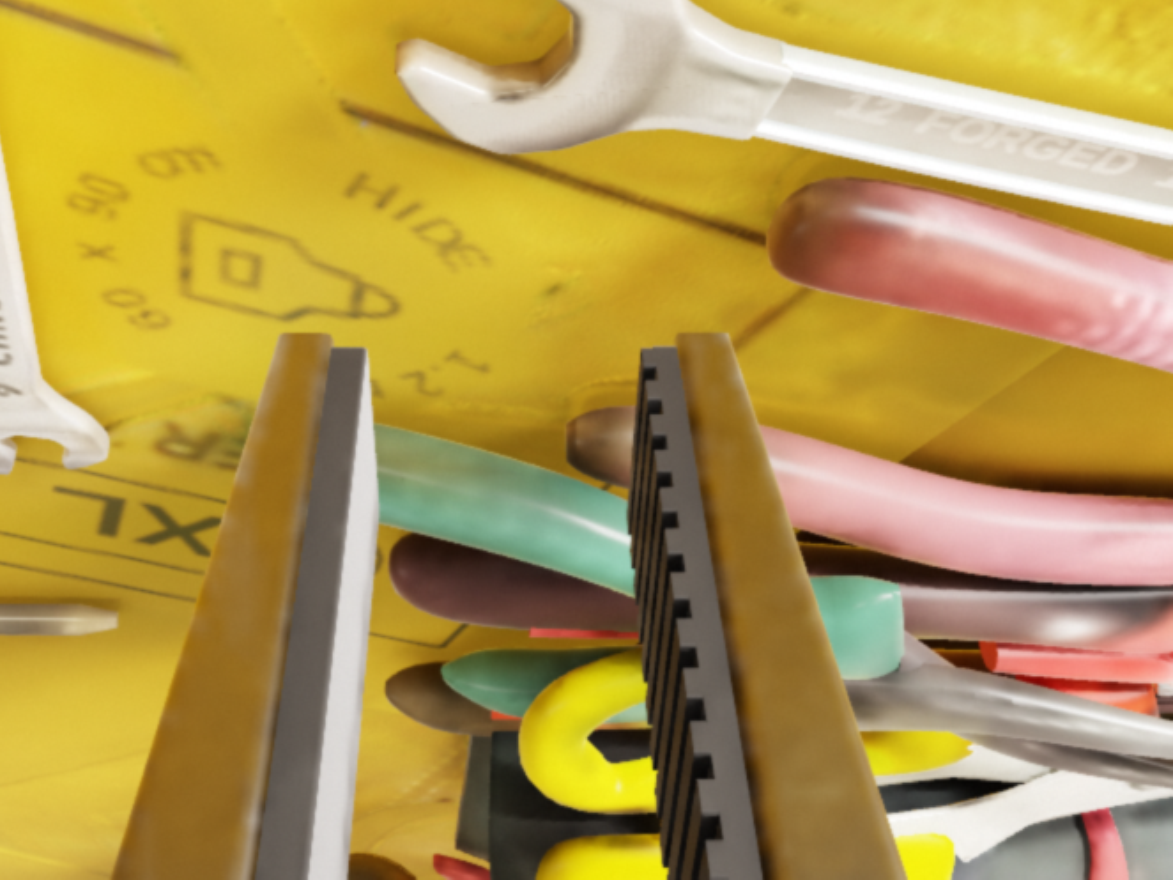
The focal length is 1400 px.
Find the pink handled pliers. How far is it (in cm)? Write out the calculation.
Position in the image: (839, 252)
Opposite edges: (965, 320), (992, 203)
Apparent size = sqrt((992 - 965)^2 + (320 - 203)^2) = 120 px
Real size: about 1.5 cm
Distance from the camera = focal length * real size / apparent size = 1400 * 1.5 / 120 = 17.5 cm
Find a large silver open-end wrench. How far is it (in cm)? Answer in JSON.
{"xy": [830, 107], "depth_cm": 16.3}
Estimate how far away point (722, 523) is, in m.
0.100
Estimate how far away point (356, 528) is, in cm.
10.8
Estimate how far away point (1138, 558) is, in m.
0.238
